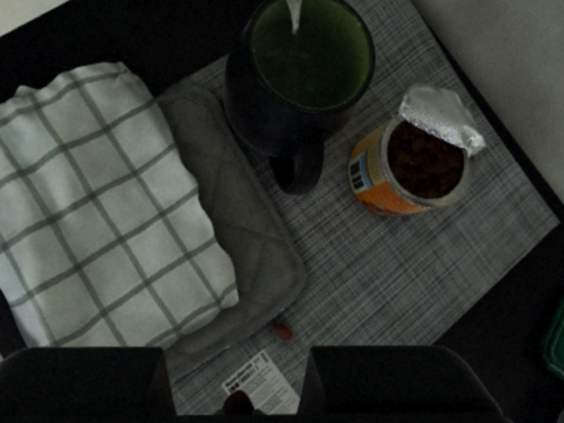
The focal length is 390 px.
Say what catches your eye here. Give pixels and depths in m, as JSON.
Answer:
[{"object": "can", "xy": [457, 136], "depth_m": 0.327}, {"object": "white checked towel", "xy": [112, 225], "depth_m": 0.285}]

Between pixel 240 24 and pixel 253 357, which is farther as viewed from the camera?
pixel 240 24

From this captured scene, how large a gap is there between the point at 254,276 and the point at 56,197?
16.4 cm

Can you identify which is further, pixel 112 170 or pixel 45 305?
pixel 112 170

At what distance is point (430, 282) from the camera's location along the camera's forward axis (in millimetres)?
377

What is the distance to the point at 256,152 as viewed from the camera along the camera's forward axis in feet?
1.16

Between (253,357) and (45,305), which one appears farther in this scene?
(253,357)

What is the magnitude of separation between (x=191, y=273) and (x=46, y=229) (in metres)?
0.11

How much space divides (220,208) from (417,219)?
190mm

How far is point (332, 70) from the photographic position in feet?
1.10

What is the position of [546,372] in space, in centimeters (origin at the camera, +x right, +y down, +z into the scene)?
(25.7, 15.8, 39.7)

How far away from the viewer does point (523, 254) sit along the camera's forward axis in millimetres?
408

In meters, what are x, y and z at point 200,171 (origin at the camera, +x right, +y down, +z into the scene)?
(-0.069, -0.033, 0.327)

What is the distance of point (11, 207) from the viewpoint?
0.26 m

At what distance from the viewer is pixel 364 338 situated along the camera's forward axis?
35.2cm

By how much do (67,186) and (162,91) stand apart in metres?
0.12

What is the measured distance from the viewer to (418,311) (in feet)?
1.21

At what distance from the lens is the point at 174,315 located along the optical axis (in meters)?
0.28
